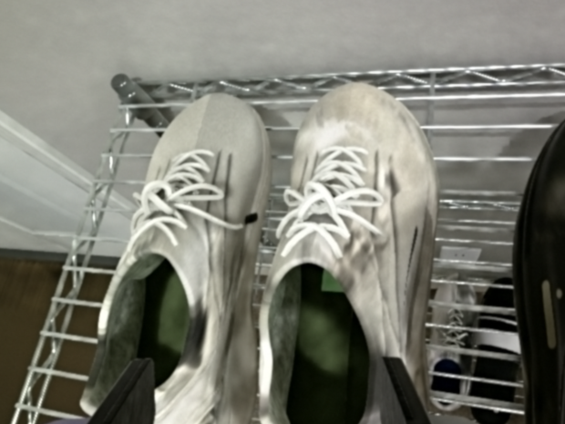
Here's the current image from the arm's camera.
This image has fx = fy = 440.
| the spot at pixel <29, 250> rearward offset from the wire rack at pixel <138, 101> | 105.3 centimetres |
| 3D dist the wire rack at pixel <138, 101> to the spot at pixel <455, 321> | 74.8 centimetres |
| dist the spot at pixel <154, 360> to the spot at pixel <123, 87> | 29.1 centimetres |
| the spot at pixel <455, 321>/the spot at pixel <117, 6> closer to camera | the spot at pixel <117, 6> |
